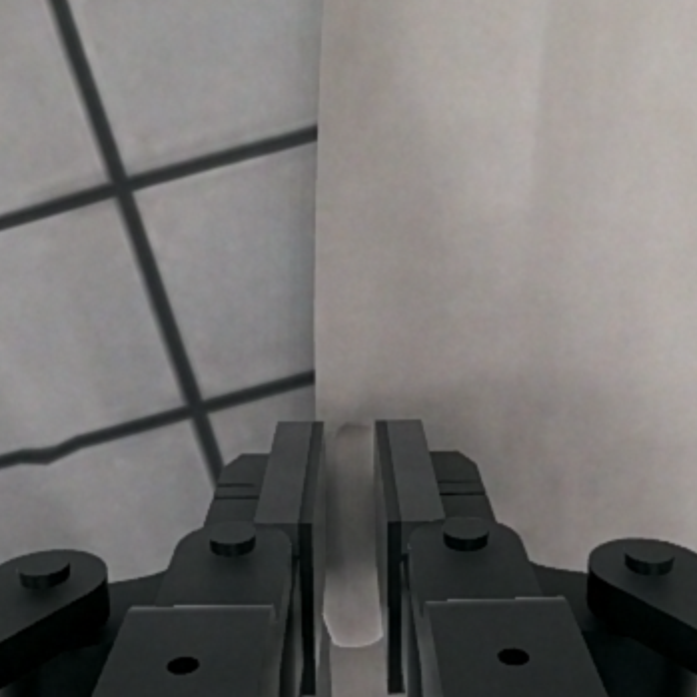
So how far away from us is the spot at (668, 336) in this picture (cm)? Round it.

Along the camera's viewing axis, the spot at (668, 336) is 17 cm out.

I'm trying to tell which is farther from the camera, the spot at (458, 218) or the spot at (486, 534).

As for the spot at (458, 218) and the spot at (486, 534), the farther away is the spot at (458, 218).

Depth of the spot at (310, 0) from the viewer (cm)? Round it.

The scene depth at the spot at (310, 0) is 16 cm.

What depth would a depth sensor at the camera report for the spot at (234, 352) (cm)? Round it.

The z-distance from the camera to the spot at (234, 352) is 18 cm.

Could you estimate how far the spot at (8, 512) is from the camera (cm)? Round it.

In camera coordinates, the spot at (8, 512) has a depth of 18 cm.

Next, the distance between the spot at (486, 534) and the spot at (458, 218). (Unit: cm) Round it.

The distance of the spot at (486, 534) from the spot at (458, 218) is about 7 cm.

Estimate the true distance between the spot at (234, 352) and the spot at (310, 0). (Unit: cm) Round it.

The spot at (234, 352) and the spot at (310, 0) sit about 6 cm from each other.

